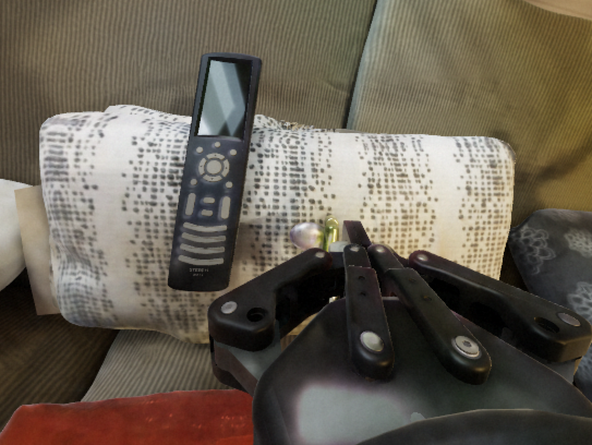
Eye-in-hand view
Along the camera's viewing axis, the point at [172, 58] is thirty-five centimetres out.
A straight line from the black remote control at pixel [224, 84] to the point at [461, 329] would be twenty-six centimetres long.
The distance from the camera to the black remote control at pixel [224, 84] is twenty-three centimetres.
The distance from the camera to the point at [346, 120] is forty-one centimetres.
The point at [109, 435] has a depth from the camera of twenty-three centimetres.
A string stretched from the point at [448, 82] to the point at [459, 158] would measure eighteen centimetres.
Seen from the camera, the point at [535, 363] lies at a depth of seven centimetres.
